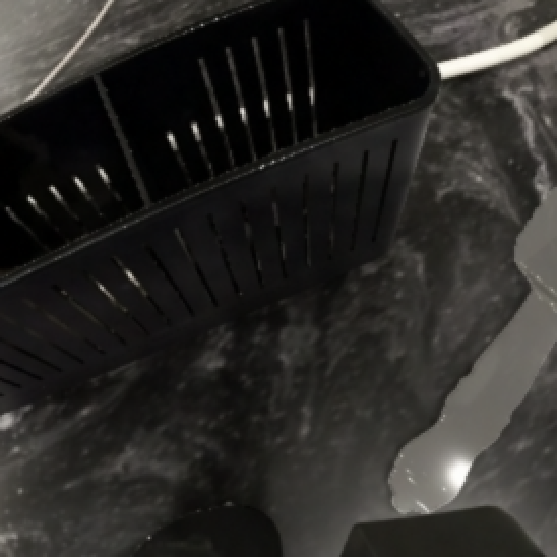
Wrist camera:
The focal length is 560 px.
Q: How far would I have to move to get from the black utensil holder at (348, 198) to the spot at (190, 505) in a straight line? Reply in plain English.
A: From the black utensil holder at (348, 198) to the spot at (190, 505) it is 13.7 centimetres.
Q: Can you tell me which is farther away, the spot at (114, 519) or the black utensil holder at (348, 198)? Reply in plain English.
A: Out of the spot at (114, 519) and the black utensil holder at (348, 198), the one further from the camera is the spot at (114, 519).
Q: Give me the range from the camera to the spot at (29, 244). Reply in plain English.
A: The camera sees the spot at (29, 244) at a depth of 22.4 centimetres.
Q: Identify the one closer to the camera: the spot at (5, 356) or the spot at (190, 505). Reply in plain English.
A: For the spot at (5, 356) versus the spot at (190, 505), closer to the camera is the spot at (5, 356).
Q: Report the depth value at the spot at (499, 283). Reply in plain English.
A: The spot at (499, 283) lies at roughly 24.6 centimetres from the camera.
